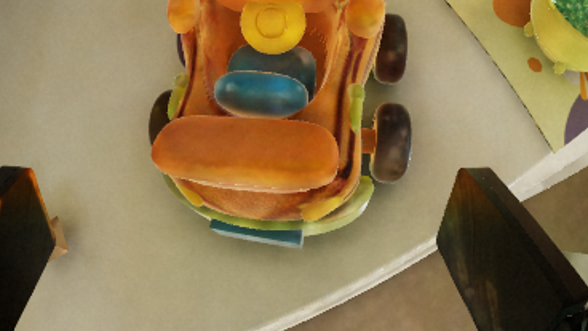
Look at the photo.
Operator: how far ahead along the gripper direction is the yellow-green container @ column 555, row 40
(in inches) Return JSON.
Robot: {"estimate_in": 2.6}
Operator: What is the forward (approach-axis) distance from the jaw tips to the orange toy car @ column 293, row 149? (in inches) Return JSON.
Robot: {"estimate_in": 0.4}
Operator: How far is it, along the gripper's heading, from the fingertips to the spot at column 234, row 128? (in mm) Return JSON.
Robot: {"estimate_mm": 18}
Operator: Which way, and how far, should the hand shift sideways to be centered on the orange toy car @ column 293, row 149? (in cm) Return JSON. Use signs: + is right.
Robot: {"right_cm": 1.1}
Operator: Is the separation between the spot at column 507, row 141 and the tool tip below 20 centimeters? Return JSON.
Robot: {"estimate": true}
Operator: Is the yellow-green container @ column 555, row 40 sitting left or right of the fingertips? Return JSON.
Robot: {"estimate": "right"}
